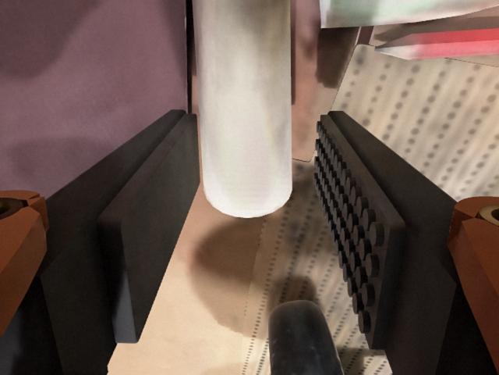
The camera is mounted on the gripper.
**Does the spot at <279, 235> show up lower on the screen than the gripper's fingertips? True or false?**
True.

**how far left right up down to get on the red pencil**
Right: 5.8 cm / up: 2.7 cm.

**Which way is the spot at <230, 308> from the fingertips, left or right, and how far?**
Left: 1.5 cm.

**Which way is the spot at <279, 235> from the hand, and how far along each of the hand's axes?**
Right: 1.0 cm / down: 5.6 cm / forward: 5.3 cm.

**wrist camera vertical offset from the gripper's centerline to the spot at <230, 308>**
Down: 11.8 cm.

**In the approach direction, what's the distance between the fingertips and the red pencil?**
1.2 cm.

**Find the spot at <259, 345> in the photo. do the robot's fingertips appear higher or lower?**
Higher.

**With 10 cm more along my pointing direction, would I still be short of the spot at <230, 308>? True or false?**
False.

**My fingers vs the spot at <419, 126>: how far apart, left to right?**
Right: 5.5 cm.

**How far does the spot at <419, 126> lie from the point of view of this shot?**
13.5 cm.

